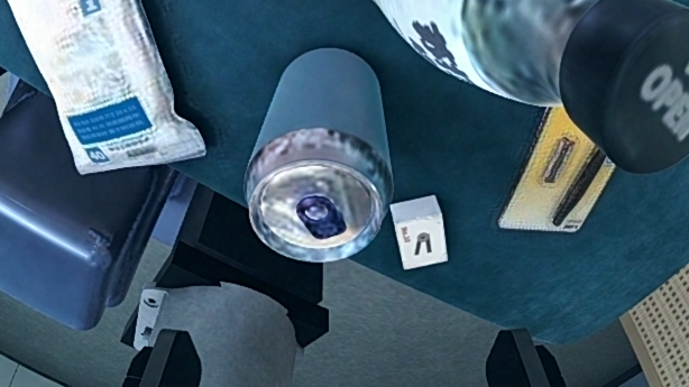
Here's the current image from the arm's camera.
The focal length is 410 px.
Q: How far forward, along the gripper's axis, is the small white box located at [415, 239] from the tips of the jaws?
Options: 17.6 cm | 28.5 cm
A: 17.6 cm
Q: Give the straight-line distance between the drink can and the tool tip.
Options: 4.1 cm | 17.3 cm | 10.7 cm | 6.6 cm
A: 6.6 cm
Q: In this camera frame, is the point at [128, 83] above or below where the gripper is pointing, i.e. should it move up or down?
Options: up | down
A: up
